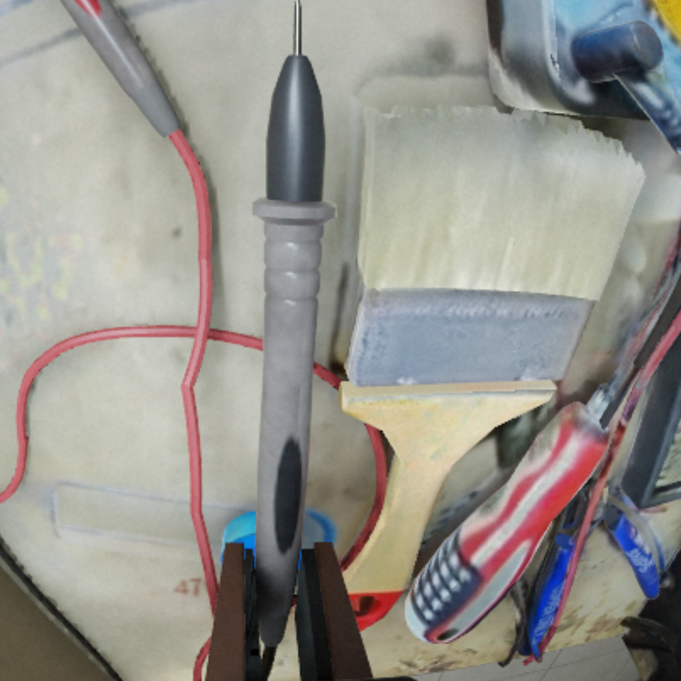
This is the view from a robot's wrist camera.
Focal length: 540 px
- Range to the black multimeter probe at (275, 554)?
[1] 2.1 centimeters
[2] 10.9 centimeters
[3] 3.6 centimeters
[4] 6.3 centimeters
- [2] 10.9 centimeters
- Can you tell how far the red multimeter lead wire at (205, 270) is from the camera?
[1] 14.0 centimeters
[2] 7.8 centimeters
[3] 25.0 centimeters
[4] 44.9 centimeters
- [1] 14.0 centimeters
- Please tell me the depth of pixel (509, 265) as seen from the camera.
[1] 3.7 centimeters
[2] 28.6 centimeters
[3] 14.4 centimeters
[4] 7.3 centimeters
- [3] 14.4 centimeters
- For the red multimeter probe at (92, 2) and the paint brush at (461, 283), which is farther from the camera?
[1] the paint brush
[2] the red multimeter probe
- [1] the paint brush
- From where this photo was taken, how far away is pixel (53, 659)?
[1] 7.5 centimeters
[2] 19.0 centimeters
[3] 11.9 centimeters
[4] 4.7 centimeters
- [2] 19.0 centimeters
- Estimate the distance between the camera and pixel (487, 131).
[1] 13.4 centimeters
[2] 40.4 centimeters
[3] 70.0 centimeters
[4] 23.3 centimeters
- [1] 13.4 centimeters
- Pixel (487, 309) — depth?
[1] 9.6 centimeters
[2] 15.2 centimeters
- [2] 15.2 centimeters
- What's the depth to pixel (287, 253)?
[1] 5.0 centimeters
[2] 8.8 centimeters
- [2] 8.8 centimeters
